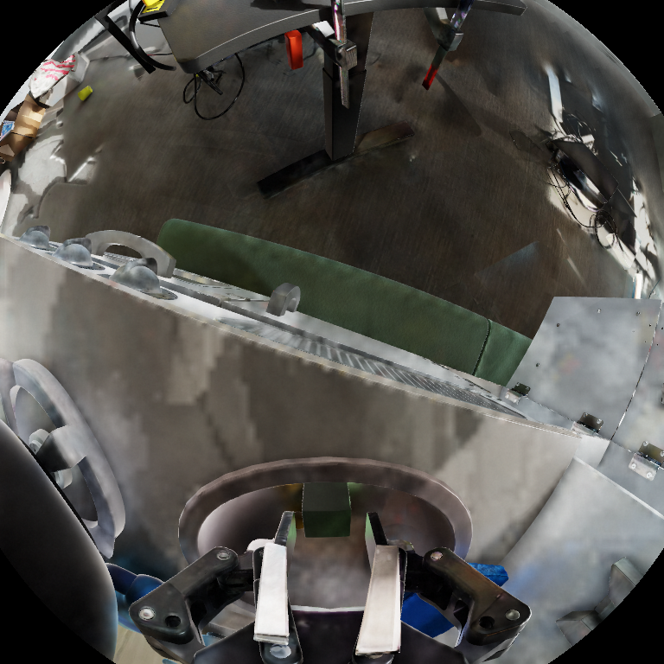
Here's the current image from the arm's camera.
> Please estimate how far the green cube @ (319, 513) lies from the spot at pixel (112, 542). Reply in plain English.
The Euclidean distance from the green cube @ (319, 513) to the spot at pixel (112, 542) measures 5.1 inches.
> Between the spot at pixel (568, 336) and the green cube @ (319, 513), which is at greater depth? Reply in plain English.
Comparing the green cube @ (319, 513) and the spot at pixel (568, 336), the more distant object is the spot at pixel (568, 336).
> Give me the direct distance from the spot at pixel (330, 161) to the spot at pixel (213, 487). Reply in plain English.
A string stretched from the spot at pixel (330, 161) to the spot at pixel (213, 487) would measure 36.3 inches.
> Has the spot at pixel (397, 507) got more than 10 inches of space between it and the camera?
No
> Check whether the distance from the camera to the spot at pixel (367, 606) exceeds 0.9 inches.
Yes
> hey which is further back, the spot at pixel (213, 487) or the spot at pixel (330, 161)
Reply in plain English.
From the camera's viewpoint, the farther of the spot at pixel (213, 487) and the spot at pixel (330, 161) is the spot at pixel (330, 161).
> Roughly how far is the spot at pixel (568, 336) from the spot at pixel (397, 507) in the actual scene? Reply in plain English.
The Euclidean distance from the spot at pixel (568, 336) to the spot at pixel (397, 507) measures 19.7 inches.
